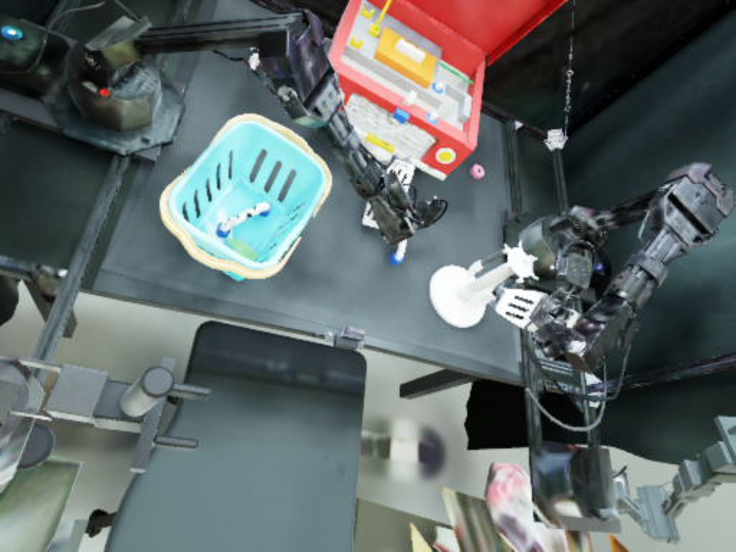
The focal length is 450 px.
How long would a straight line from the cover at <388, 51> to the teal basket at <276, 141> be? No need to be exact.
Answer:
11 in
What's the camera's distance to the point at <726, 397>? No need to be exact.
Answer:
32 in
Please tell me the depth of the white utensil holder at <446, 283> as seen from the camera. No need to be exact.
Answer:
37 in
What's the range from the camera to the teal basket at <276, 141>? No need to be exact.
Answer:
30 in
